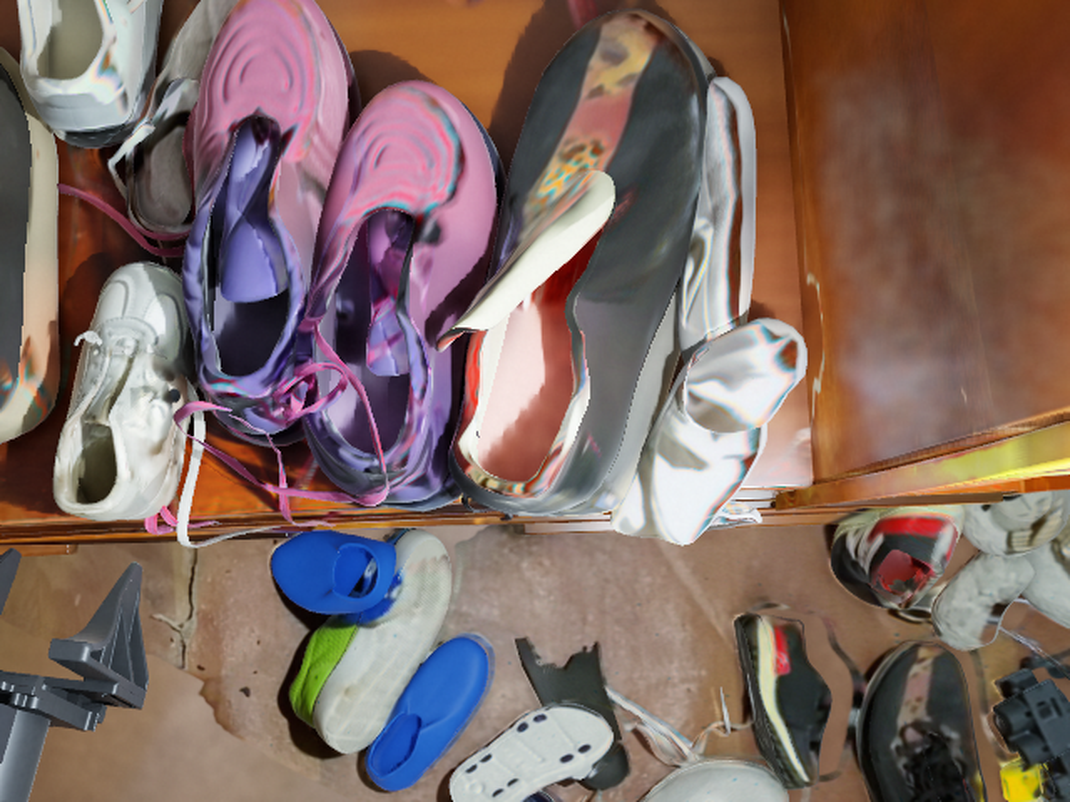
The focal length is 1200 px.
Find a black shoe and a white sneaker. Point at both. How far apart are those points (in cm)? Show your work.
Black shoe: pixel (796, 699), depth: about 133.9 cm
White sneaker: pixel (107, 477), depth: about 78.2 cm
Gap across the image: about 63.9 cm
Depth gap = 133.9 - 78.2 = 55.7 cm
Straight-line distance = sqrt(gap across the image^2 + depth gap^2) = sqrt(63.9^2 + 55.7^2) = 84.8 cm
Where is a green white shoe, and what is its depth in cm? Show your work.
Location: (353, 652)
Edges: (317, 732), (433, 534)
Size in pixels = sqrt((433 - 317)^2 + (732 - 534)^2) = 229 px
Actual size: about 26.0 cm
Distance = focal length * actual size / size in pixels = 1200 * 26.0 / 229 = 136.2 cm
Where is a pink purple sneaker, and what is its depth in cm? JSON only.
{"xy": [233, 294], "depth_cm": 72.9}
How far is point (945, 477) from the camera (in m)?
0.498
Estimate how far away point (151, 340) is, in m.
0.758
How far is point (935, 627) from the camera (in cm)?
136.6
